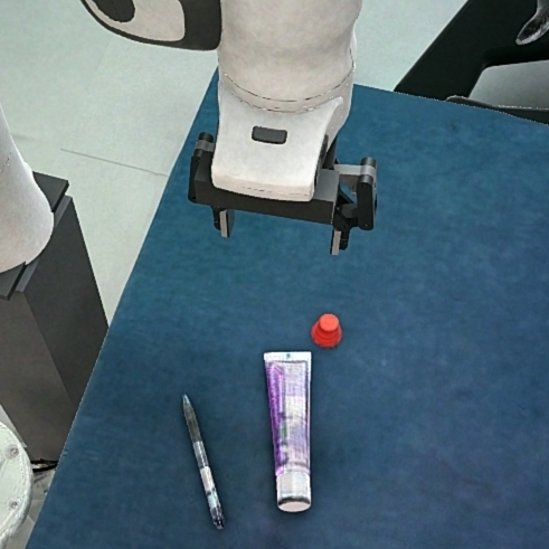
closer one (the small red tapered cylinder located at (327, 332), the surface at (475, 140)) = the small red tapered cylinder located at (327, 332)
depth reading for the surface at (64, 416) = 50 inches
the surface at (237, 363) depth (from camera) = 35 inches
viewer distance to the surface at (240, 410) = 34 inches
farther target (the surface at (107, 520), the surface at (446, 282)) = the surface at (446, 282)
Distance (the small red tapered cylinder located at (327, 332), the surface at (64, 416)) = 22 inches
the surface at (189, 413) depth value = 34 inches
